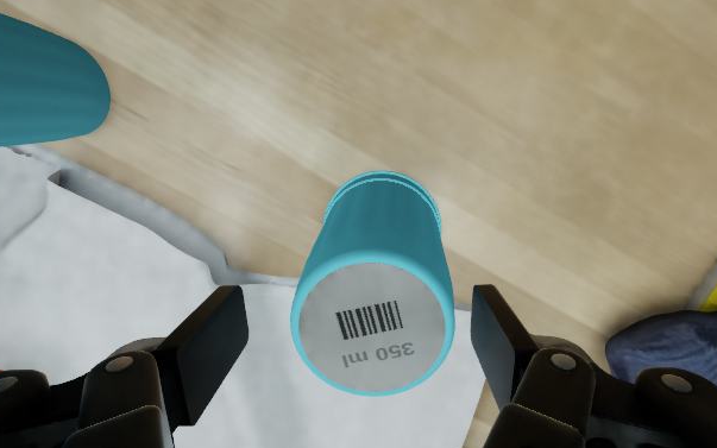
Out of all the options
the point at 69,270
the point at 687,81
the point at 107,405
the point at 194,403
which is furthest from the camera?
the point at 69,270

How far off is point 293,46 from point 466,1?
0.098 m

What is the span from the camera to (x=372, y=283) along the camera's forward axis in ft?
0.350

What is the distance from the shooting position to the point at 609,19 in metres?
0.178

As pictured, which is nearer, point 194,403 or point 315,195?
point 194,403

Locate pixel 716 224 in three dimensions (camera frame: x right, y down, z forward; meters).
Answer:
(0.224, 0.000, 0.200)

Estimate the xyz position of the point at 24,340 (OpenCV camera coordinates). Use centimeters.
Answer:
(-23.8, 8.4, 26.9)

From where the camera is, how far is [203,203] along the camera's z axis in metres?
0.230

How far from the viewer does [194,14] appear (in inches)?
7.89

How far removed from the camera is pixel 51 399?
0.074 m

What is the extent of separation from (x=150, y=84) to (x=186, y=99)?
0.021 m

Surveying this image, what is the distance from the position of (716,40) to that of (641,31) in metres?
0.041

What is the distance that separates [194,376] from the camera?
0.293 ft

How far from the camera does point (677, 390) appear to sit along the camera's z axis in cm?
5.9

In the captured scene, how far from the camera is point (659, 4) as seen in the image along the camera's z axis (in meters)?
0.174

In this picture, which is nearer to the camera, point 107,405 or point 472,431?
point 107,405

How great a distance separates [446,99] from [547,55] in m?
0.059

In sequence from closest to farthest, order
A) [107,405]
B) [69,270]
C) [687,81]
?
1. [107,405]
2. [687,81]
3. [69,270]

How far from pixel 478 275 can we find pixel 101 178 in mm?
247

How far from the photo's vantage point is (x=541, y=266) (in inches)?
8.59

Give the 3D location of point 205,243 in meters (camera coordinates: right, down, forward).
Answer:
(-0.098, 0.013, 0.235)

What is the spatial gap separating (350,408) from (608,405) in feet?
0.748

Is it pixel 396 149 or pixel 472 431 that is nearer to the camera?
pixel 396 149
